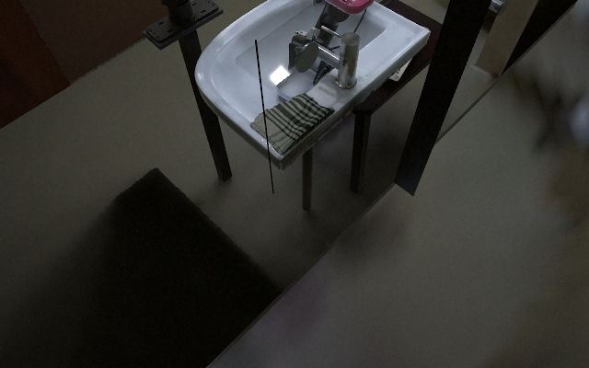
Is it the striped cloth at (294, 114) or the point at (150, 322) that's closer to the camera? Return JSON.
Answer: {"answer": "striped cloth at (294, 114)"}
Estimate how far the striped cloth at (294, 114) lies from the point at (222, 25) in the physical scene. (in meters) Return JSON.
Answer: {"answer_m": 1.55}
How far from the camera would you say the point at (436, 47) is (meters)? Return JSON.
Answer: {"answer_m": 1.29}
Does the chrome basin tap at (347, 65) appear closer to the camera than the point at (49, 169) in this picture? Return JSON.
Answer: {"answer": true}
